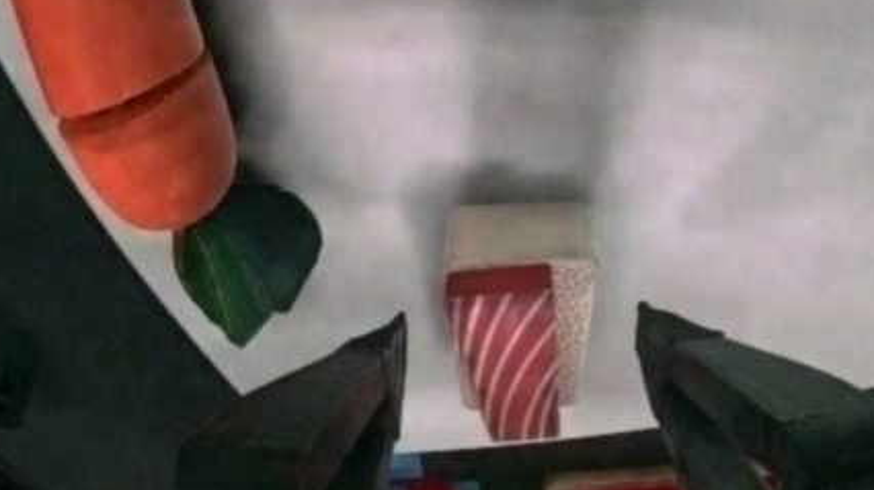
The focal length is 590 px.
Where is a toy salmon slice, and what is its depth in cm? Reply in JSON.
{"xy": [481, 318], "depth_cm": 14.3}
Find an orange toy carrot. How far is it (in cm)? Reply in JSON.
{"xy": [171, 126], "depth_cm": 10.1}
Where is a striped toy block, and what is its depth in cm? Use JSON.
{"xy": [546, 226], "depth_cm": 15.3}
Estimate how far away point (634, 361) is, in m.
0.22
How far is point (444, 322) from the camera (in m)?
0.20
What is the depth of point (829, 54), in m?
0.13
